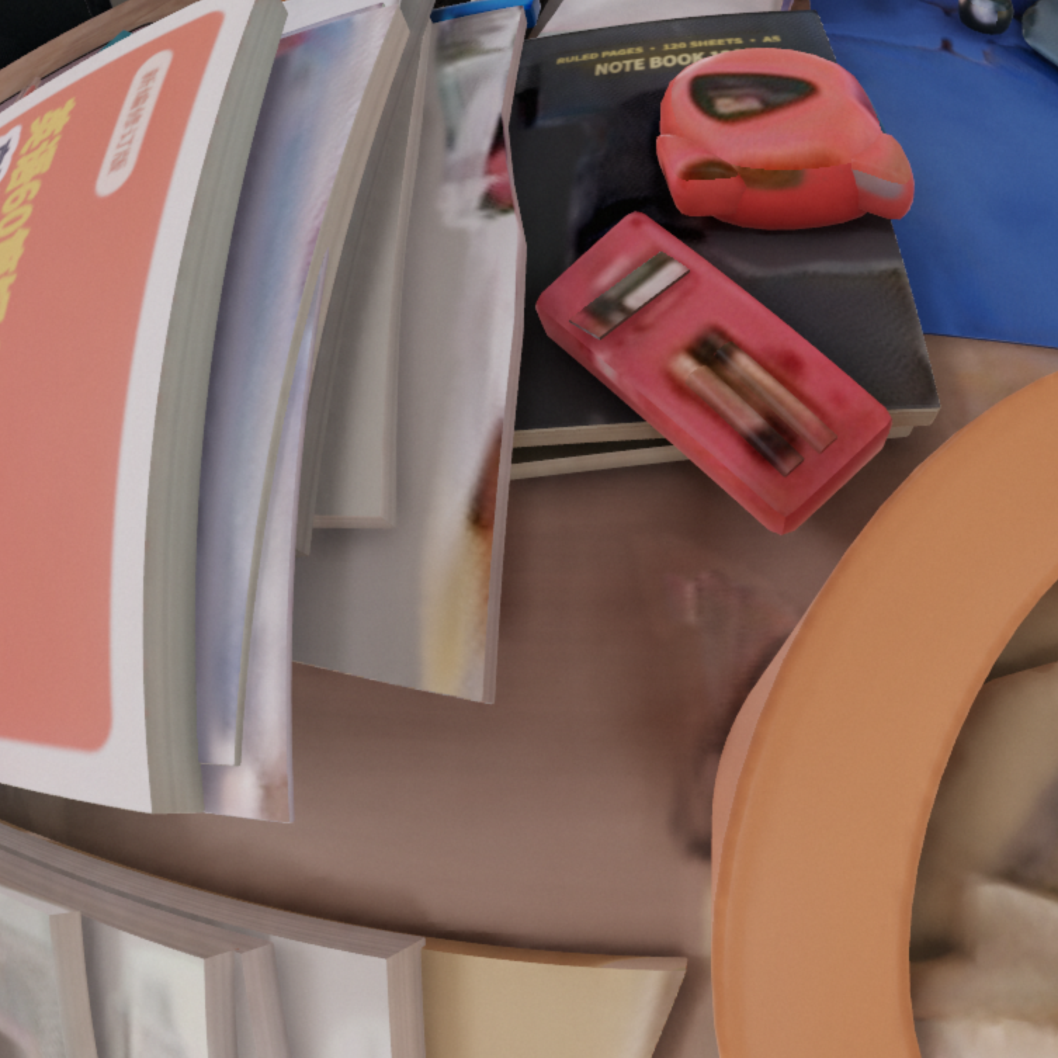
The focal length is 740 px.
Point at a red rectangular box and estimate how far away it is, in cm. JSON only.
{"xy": [772, 448], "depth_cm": 18.3}
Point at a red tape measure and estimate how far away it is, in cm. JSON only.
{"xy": [735, 163], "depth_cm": 20.8}
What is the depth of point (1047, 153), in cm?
27.2
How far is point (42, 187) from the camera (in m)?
0.127
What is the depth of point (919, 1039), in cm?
6.4
